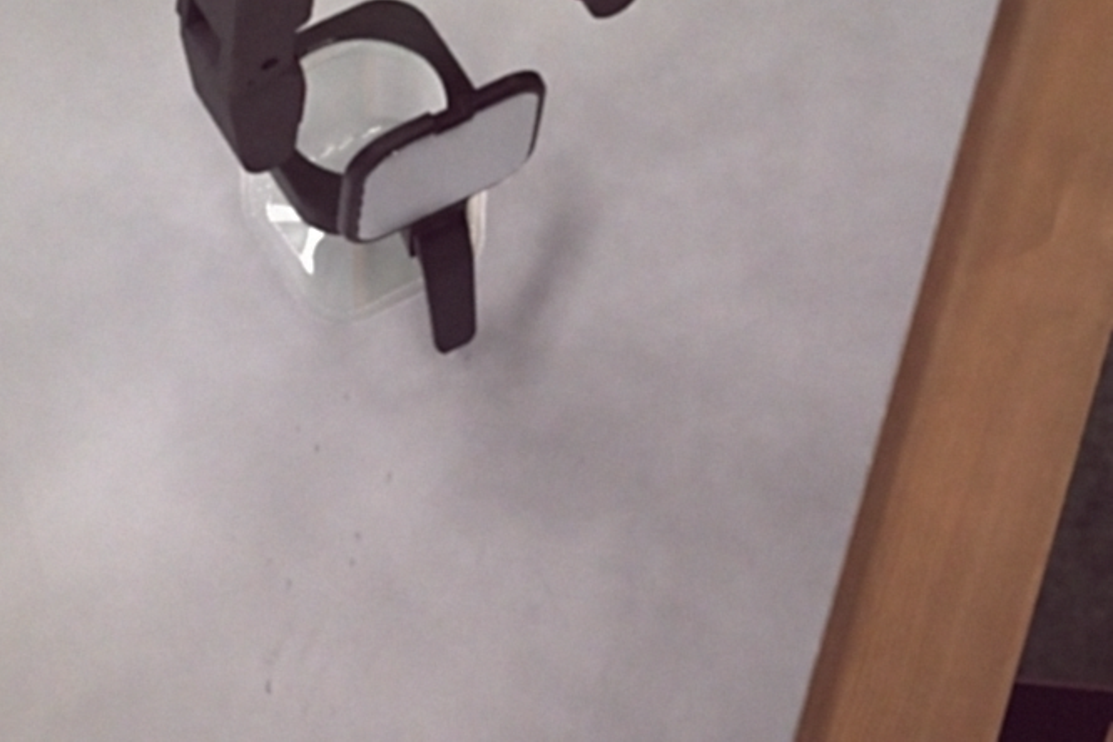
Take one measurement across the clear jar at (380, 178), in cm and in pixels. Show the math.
True size: about 11.1 cm
Endpoints: (334, 323), (431, 21)
Size in pixels = sqrt((431 - 334)^2 + (323 - 21)^2) = 317 px
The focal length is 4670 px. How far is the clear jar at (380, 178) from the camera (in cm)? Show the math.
Depth = focal length * true size / size in pixels = 4670 * 11.1 / 317 = 163.5 cm
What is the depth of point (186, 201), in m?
1.652
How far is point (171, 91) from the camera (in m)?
1.675
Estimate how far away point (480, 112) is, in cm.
149.4
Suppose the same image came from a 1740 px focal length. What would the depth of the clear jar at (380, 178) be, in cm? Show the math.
Depth = focal length * true size / size in pixels = 1740 * 11.1 / 317 = 60.9 cm
